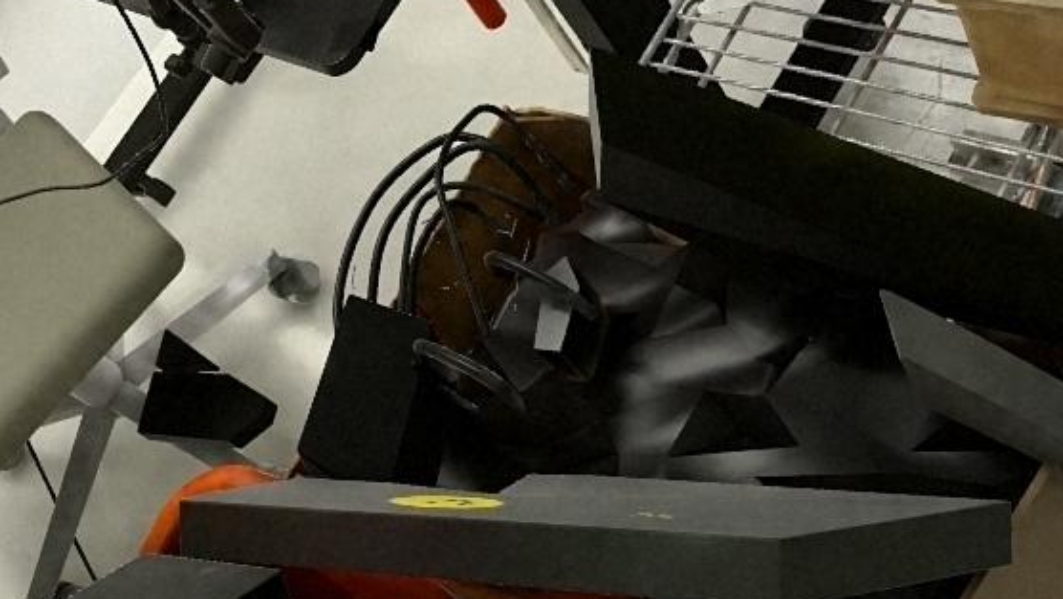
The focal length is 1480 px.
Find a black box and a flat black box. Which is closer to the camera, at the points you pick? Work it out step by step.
Black box: at (976, 247), depth ≈ 54.4 cm
Flat black box: at (708, 523), depth ≈ 48.3 cm
Comparison: 48.3 < 54.4
Closer to the camera: flat black box
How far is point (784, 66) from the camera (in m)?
0.931
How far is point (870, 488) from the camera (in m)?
0.590
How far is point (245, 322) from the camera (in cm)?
212.0
